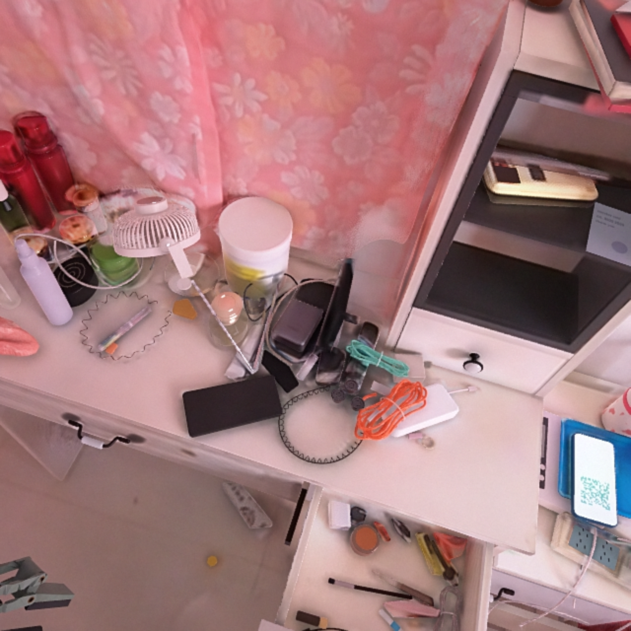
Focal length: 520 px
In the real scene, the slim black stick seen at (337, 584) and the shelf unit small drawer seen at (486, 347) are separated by 42.3 cm, point to point.
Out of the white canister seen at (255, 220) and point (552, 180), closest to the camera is point (552, 180).
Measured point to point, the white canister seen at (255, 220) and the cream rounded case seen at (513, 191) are 39.0 cm apart.
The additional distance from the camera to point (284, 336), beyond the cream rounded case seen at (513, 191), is 19.5 cm.
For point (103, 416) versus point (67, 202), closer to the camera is point (103, 416).
